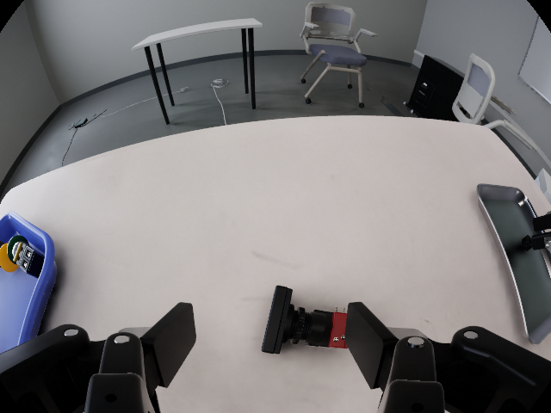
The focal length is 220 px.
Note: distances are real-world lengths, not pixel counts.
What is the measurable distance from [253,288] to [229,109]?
1.844 metres

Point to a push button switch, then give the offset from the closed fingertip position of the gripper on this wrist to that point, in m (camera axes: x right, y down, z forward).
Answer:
[34, 259], offset (-0.250, 0.001, 0.032)

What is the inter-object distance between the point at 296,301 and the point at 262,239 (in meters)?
0.063

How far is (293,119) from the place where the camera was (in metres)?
0.317

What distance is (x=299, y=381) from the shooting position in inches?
4.98

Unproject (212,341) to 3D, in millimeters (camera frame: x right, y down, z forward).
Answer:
(-48, 101, 143)

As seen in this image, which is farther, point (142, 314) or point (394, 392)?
point (142, 314)

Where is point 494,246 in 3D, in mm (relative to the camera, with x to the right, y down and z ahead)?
(281, 51, 186)

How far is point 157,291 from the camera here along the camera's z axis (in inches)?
6.46

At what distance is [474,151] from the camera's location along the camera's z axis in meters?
0.305

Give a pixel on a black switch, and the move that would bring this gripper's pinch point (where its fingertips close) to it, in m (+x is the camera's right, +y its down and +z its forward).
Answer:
(306, 325), offset (0.023, 0.024, 0.032)

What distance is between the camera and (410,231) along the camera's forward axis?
0.664 feet

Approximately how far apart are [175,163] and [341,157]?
0.207m

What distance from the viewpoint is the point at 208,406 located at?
0.111 meters

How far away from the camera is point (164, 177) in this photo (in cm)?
24.3

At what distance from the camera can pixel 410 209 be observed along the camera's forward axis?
220 mm

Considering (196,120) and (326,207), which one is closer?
(326,207)

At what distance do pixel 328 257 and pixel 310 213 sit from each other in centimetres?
4.8

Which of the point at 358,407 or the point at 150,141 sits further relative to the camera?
the point at 150,141
